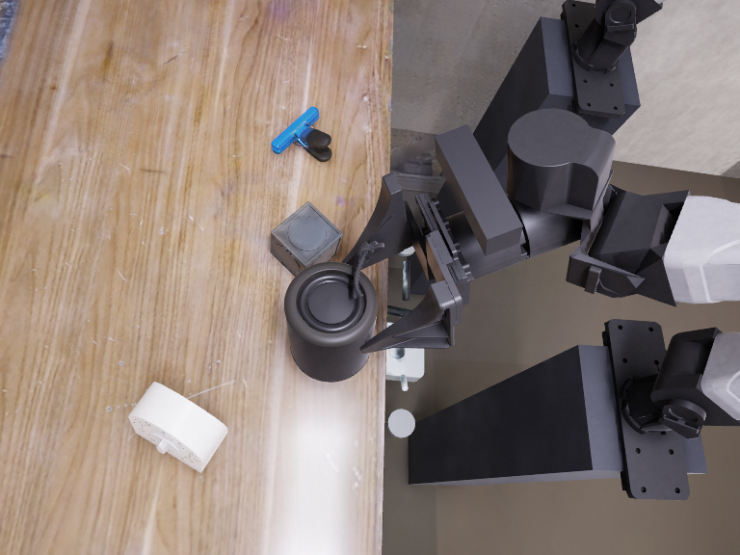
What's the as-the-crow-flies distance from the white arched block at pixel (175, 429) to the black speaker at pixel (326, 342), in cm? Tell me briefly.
It comes to 15.0 cm.

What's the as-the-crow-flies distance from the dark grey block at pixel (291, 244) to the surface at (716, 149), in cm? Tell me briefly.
It comes to 174.0 cm.

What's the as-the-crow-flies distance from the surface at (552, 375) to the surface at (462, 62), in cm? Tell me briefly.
It comes to 105.3 cm.

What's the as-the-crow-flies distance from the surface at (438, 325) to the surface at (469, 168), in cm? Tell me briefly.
It comes to 14.4 cm.

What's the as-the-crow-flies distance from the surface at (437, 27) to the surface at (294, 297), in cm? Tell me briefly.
It comes to 115.3 cm.

